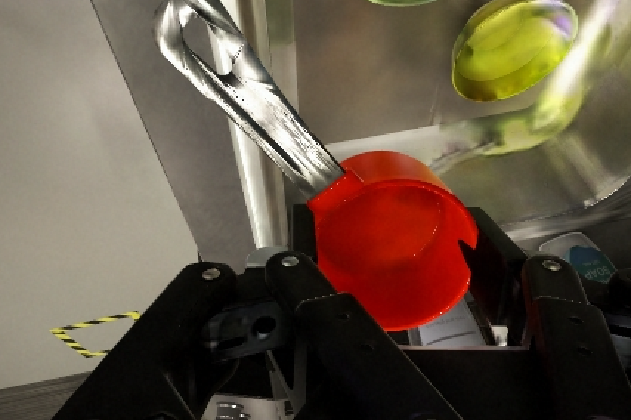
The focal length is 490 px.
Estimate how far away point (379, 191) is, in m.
0.175
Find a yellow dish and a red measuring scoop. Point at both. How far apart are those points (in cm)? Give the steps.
Yellow dish: pixel (520, 36), depth ≈ 49.0 cm
Red measuring scoop: pixel (384, 204), depth ≈ 17.8 cm
Difference in the image plane ≈ 25.8 cm
Depth difference = 49.0 - 17.8 = 31.2 cm
Straight-line distance = sqrt(difference in the image plane^2 + depth difference^2) = sqrt(25.8^2 + 31.2^2) = 40.5 cm
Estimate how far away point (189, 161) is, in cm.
36.7
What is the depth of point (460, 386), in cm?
8.5
